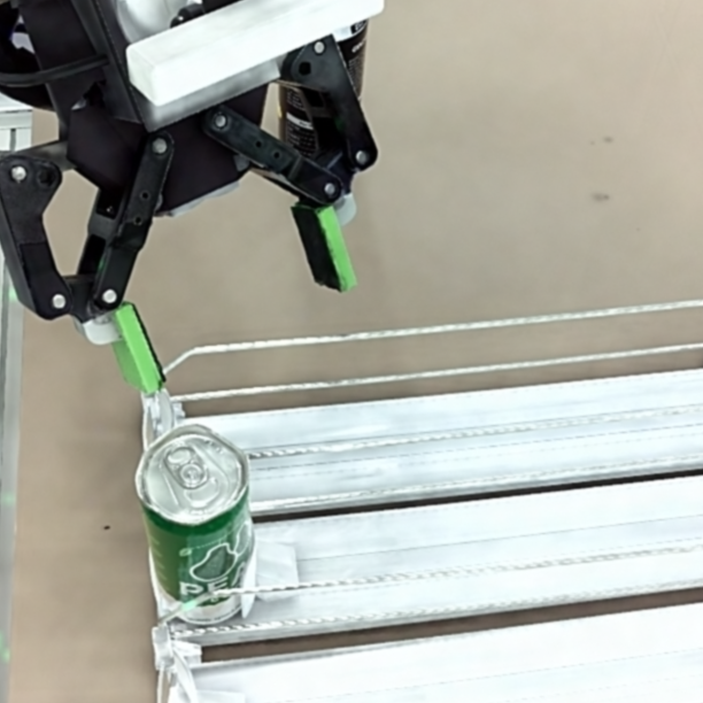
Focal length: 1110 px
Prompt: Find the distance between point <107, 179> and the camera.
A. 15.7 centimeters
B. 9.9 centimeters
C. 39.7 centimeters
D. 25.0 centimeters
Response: C

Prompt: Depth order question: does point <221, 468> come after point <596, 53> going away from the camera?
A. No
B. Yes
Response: A

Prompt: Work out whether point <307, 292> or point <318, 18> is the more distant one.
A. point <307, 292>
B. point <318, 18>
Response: A

